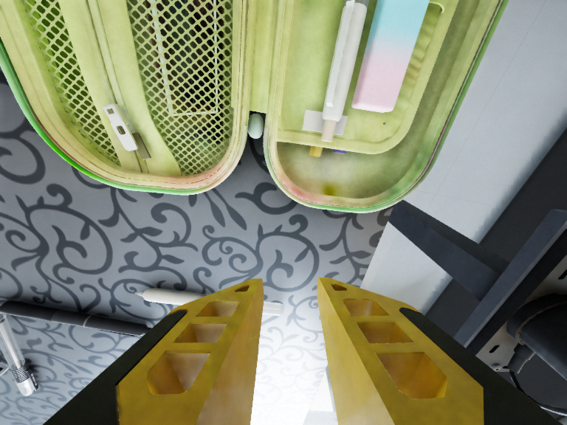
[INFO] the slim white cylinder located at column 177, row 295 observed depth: 0.17m.
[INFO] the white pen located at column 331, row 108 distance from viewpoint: 0.10m.
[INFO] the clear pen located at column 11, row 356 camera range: 0.20m.
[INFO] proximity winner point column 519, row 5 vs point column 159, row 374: Point column 159, row 374.
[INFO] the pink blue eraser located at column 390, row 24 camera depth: 0.08m.
